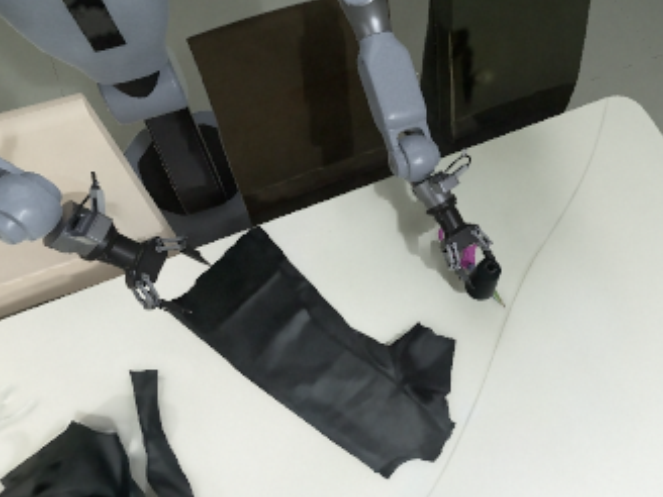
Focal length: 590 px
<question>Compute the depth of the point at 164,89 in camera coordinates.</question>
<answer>Roughly 1.50 meters from the viewpoint.</answer>
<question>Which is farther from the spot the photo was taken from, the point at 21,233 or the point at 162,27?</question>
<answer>The point at 162,27 is the farther one.</answer>
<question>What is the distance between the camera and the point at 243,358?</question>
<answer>About 1.29 meters from the camera.</answer>
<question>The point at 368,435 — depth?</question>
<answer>Maybe 1.21 meters.</answer>
